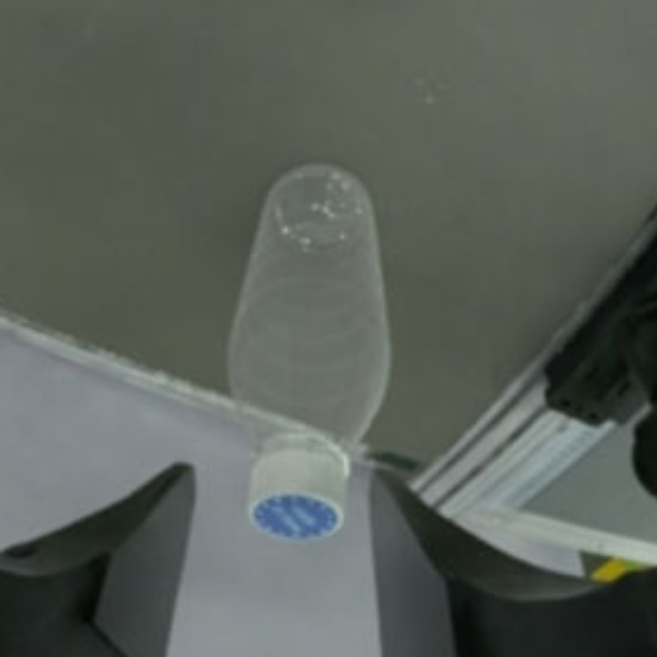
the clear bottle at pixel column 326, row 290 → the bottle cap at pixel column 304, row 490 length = 7.7 cm
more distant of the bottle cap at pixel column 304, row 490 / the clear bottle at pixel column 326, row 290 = The clear bottle
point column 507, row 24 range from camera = 25.2 cm
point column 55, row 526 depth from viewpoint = 35.4 cm
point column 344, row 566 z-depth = 45.7 cm
